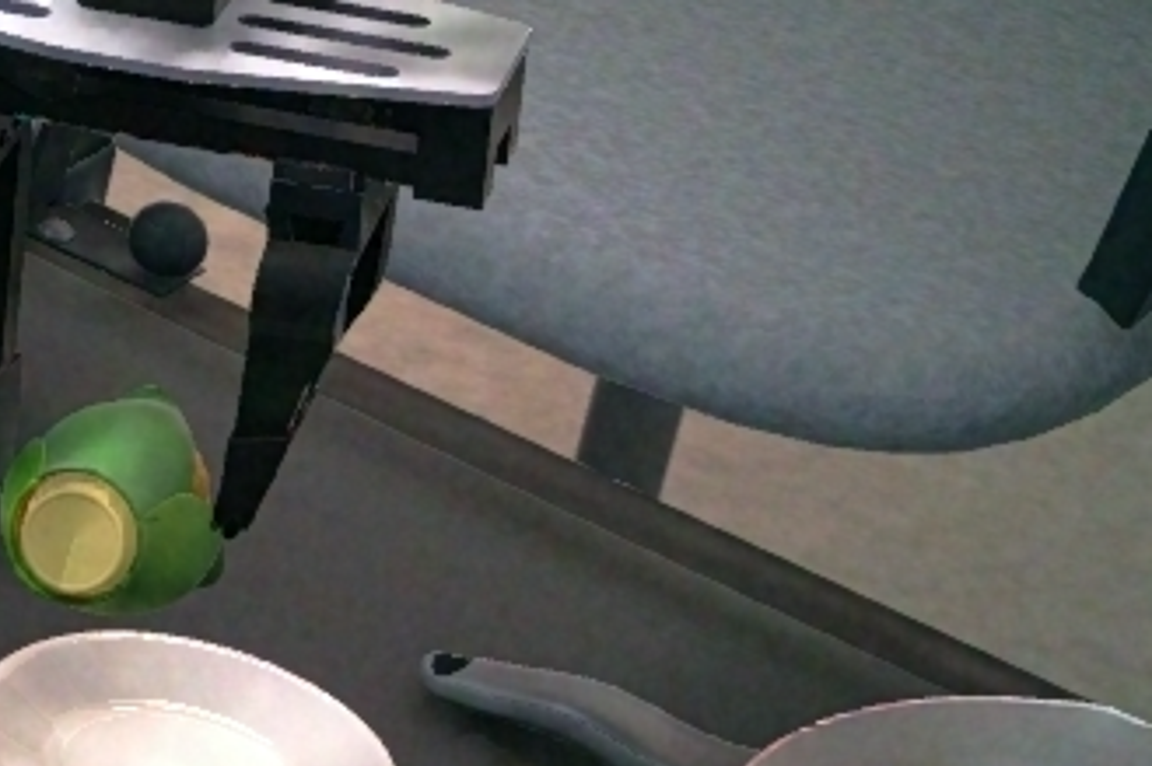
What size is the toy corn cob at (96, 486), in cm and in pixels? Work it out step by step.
True size ≈ 4.5 cm
Endpoints: (68, 416), (146, 611)
Size in pixels = sqrt((146 - 68)^2 + (611 - 416)^2) = 210 px
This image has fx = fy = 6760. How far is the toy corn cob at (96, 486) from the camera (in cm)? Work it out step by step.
Distance from the camera = focal length * true size / size in pixels = 6760 * 4.5 / 210 = 144.9 cm
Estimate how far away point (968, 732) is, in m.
1.562
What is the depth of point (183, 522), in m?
1.416
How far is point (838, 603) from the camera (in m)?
1.662
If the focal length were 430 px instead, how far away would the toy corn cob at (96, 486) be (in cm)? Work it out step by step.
Distance from the camera = focal length * true size / size in pixels = 430 * 4.5 / 210 = 9.2 cm
